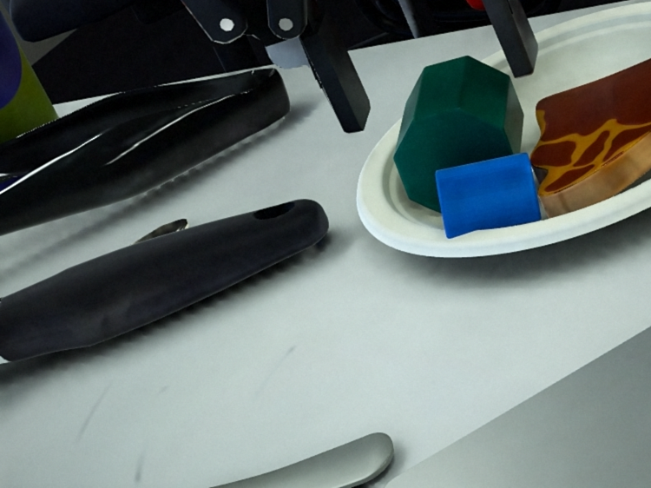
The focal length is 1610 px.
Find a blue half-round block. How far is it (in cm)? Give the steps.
Location: (469, 194)
Edges: (440, 205), (535, 185)
Span in the image = √((535 - 440)² + (205 - 185)²) = 97 px
Real span ≈ 2.9 cm
Depth = focal length × real span / span in the image = 1610 × 2.9 / 97 = 48.1 cm
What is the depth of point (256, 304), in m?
0.532
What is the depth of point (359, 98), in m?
0.536
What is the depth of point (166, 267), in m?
0.535
